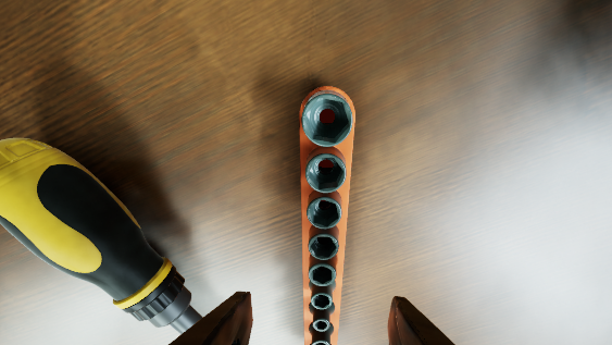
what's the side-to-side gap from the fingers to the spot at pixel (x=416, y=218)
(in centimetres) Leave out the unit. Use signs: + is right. 4.0
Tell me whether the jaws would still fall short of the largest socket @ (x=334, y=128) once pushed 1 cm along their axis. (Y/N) Y
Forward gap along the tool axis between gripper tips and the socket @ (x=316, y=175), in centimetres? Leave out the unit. 2.2
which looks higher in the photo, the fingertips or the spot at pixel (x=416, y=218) the spot at pixel (x=416, y=218)
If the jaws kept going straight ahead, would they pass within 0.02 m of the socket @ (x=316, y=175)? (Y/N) N
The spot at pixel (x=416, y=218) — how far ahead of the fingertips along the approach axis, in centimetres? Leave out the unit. 3.6
